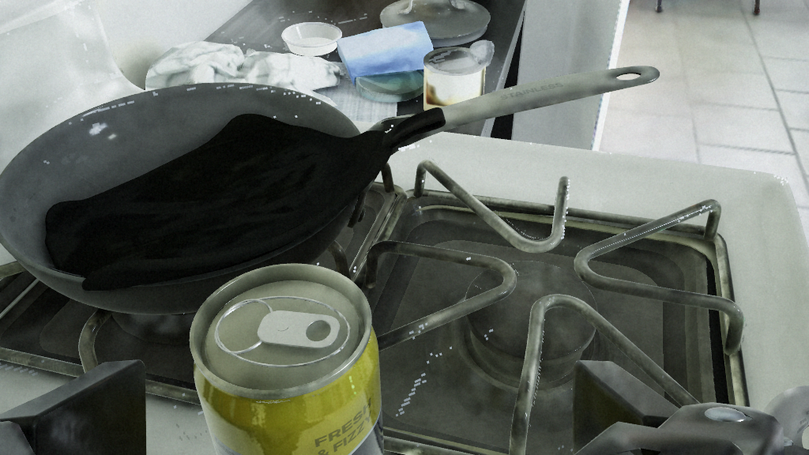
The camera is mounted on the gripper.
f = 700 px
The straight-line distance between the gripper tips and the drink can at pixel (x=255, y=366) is 7.0 cm.
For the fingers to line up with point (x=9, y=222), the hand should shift 20.4 cm to the left.
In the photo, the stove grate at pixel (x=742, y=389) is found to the right of the gripper.
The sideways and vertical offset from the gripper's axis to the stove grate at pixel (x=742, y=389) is 18.3 cm to the right and 5.4 cm down.
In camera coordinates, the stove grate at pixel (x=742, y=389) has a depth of 36.0 cm.
